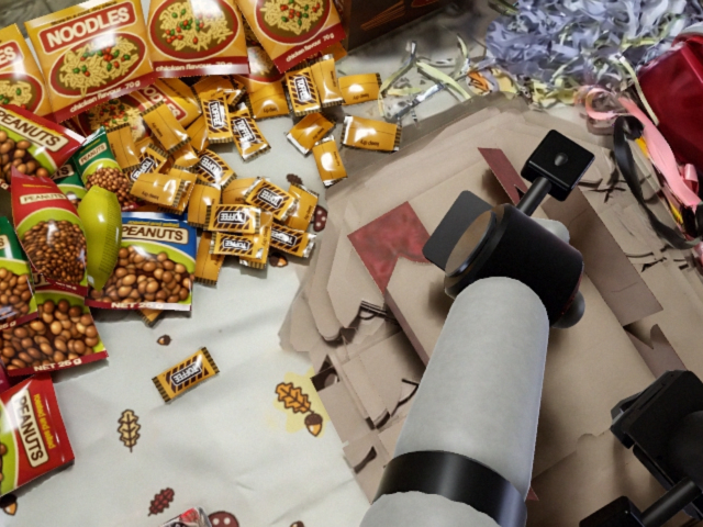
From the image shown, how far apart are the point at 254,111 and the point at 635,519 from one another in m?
0.488

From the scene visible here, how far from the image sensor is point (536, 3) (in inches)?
28.65

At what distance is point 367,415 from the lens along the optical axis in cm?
63.8

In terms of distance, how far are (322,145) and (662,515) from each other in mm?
433

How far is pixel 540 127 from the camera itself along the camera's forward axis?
0.706 meters

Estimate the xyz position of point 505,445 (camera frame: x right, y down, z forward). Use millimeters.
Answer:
(65, 77, 295)

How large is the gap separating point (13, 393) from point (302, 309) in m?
0.263

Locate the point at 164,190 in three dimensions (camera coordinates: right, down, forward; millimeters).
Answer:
(-172, -67, 643)

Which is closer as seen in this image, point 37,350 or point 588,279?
point 37,350

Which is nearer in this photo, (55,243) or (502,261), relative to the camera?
(502,261)

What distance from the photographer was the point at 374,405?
632 millimetres

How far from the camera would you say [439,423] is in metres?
0.301

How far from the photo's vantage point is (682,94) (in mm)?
668

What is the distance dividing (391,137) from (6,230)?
14.31 inches

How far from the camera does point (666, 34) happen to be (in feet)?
2.292

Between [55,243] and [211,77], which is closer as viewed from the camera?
[55,243]

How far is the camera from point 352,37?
698 mm
